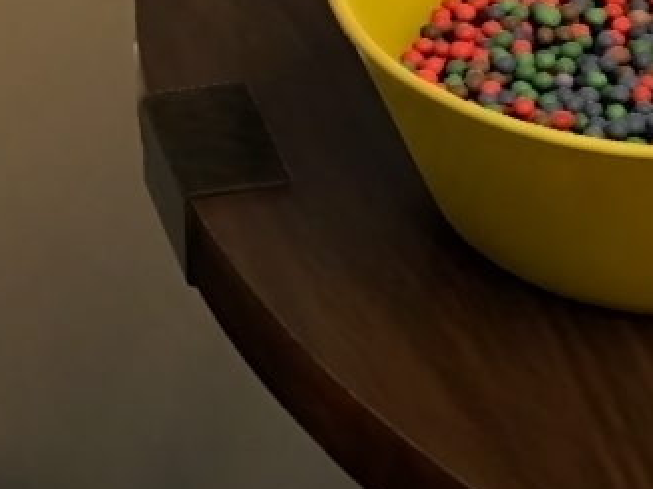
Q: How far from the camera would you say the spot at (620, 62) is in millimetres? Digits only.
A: 1037
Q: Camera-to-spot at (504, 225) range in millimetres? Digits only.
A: 985
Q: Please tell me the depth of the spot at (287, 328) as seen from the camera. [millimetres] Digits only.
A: 995
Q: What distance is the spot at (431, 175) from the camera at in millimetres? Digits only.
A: 1001
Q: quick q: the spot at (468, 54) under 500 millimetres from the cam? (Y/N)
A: N
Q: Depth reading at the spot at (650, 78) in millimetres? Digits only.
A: 1026
